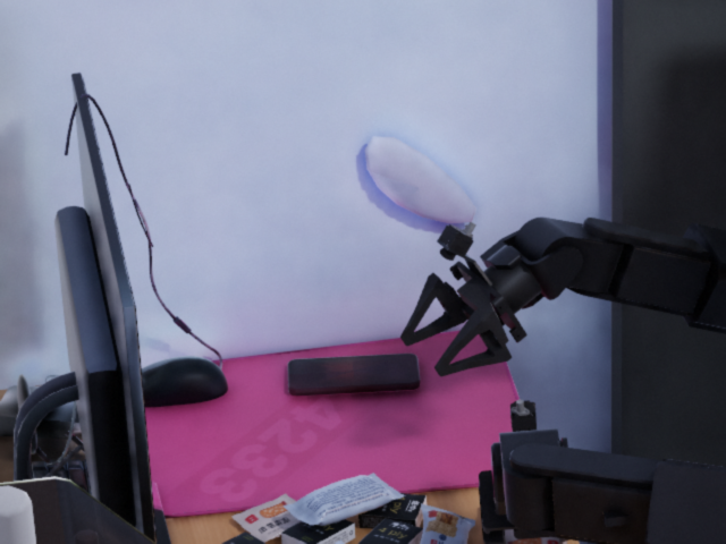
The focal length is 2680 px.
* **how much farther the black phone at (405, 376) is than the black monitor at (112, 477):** 0.53 m
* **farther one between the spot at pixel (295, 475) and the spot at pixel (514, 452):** the spot at pixel (295, 475)
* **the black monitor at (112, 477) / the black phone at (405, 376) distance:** 0.61 m
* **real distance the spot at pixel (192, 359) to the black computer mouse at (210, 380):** 0.03 m
